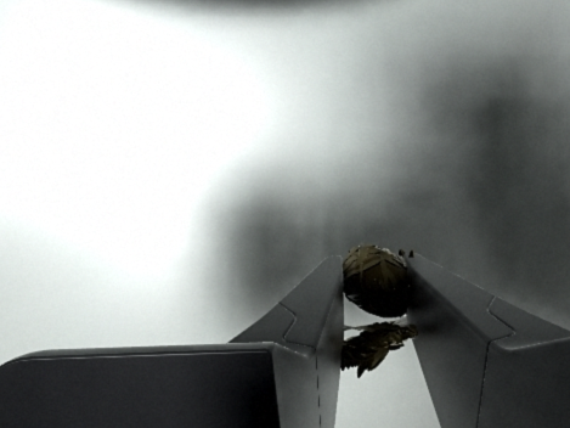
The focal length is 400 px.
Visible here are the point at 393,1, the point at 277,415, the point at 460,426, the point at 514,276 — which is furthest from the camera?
the point at 514,276

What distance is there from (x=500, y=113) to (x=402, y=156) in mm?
42

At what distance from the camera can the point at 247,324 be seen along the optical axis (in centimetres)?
17.0

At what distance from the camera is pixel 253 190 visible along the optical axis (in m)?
0.158

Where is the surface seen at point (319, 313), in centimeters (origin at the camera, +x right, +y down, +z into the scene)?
(0.7, 1.8, 7.1)

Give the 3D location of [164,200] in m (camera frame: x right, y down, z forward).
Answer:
(-0.044, -0.005, 0.159)

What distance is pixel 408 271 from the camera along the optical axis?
0.095 meters

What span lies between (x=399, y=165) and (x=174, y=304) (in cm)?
10.7

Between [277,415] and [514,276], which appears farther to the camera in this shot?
[514,276]

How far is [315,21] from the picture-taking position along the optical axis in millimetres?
144

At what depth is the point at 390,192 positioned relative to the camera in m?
0.157

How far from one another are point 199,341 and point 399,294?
0.346 feet

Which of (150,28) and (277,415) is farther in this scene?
(150,28)

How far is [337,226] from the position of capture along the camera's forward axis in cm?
16.0

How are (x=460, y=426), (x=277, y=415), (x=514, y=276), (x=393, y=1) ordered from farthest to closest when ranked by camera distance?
(x=514, y=276) → (x=393, y=1) → (x=460, y=426) → (x=277, y=415)

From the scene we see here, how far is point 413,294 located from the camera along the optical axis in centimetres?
9.1

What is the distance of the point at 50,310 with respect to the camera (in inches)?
6.70

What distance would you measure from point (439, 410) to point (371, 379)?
103 millimetres

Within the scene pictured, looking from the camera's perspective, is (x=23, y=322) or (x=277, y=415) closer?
(x=277, y=415)

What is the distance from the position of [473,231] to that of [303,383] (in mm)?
134

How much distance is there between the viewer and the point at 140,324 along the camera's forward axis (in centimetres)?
17.1

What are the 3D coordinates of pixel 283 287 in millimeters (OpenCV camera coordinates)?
(1, 31, 167)

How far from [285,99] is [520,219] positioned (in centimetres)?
11.0
